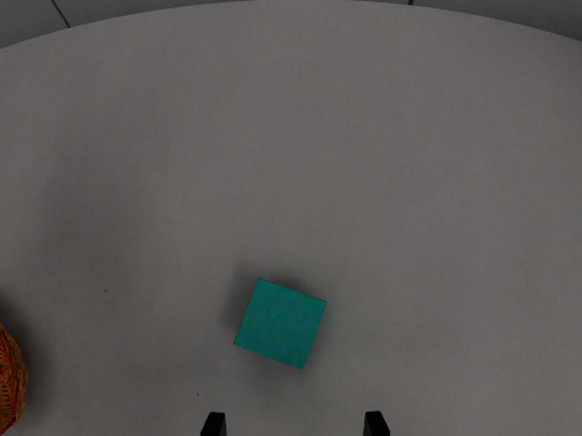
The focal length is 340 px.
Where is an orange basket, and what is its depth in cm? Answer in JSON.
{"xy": [0, 379], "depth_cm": 17.9}
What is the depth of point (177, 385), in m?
0.195
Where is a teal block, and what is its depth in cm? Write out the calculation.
Location: (290, 330)
Edge pixels: (245, 311), (315, 335)
Apparent span = √((315 - 245)² + (335 - 311)²) = 74 px
Physical span ≈ 3.9 cm
Depth = focal length · physical span / apparent span = 340 · 3.9 / 74 = 17.9 cm
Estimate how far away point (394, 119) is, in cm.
26.4
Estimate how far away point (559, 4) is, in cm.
28.5
